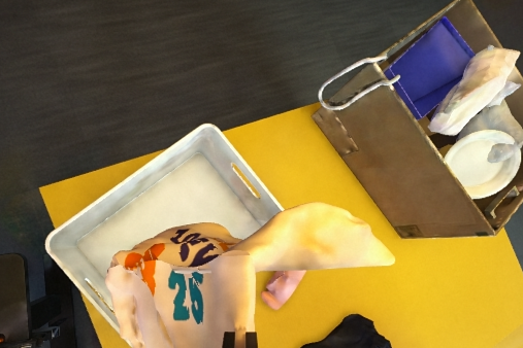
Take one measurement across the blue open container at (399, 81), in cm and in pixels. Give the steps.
Real size ≈ 16.4 cm
Edge pixels: (385, 54), (419, 119)
Size in the image = √((419 - 385)² + (119 - 54)²) = 73 px
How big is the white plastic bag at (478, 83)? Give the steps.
Real size ≈ 22.3 cm
Edge pixels: (444, 133), (504, 48)
Size in the image = √((504 - 444)² + (133 - 48)²) = 104 px
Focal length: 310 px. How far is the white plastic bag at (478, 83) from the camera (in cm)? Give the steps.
Distance from the camera = focal length · real size / size in the image = 310 · 22.3 / 104 = 66.5 cm
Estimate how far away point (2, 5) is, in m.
1.371
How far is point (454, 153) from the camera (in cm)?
73.1
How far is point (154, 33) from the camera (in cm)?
155.6
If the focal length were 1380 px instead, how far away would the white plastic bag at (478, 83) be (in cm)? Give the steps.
Distance from the camera = focal length · real size / size in the image = 1380 · 22.3 / 104 = 295.9 cm
